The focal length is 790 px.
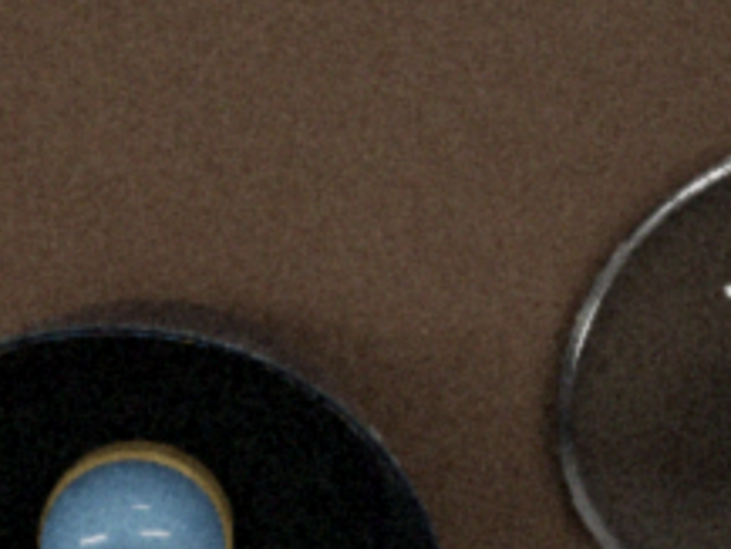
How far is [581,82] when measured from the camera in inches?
10.77

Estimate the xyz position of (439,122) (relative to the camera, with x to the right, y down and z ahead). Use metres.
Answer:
(0.021, -0.045, 0.268)

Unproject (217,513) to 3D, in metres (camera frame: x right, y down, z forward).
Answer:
(-0.050, 0.080, 0.246)

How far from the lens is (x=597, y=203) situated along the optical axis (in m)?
0.278

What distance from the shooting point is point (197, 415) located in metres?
0.259

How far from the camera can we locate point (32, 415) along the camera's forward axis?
25.1cm

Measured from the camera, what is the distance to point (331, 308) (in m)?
0.268

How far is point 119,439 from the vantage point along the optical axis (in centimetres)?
25.6

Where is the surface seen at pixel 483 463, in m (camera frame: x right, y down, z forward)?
(0.040, 0.070, 0.281)

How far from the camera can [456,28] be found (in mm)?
266

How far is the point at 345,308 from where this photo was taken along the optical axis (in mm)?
268

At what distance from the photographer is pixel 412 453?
27.6 centimetres
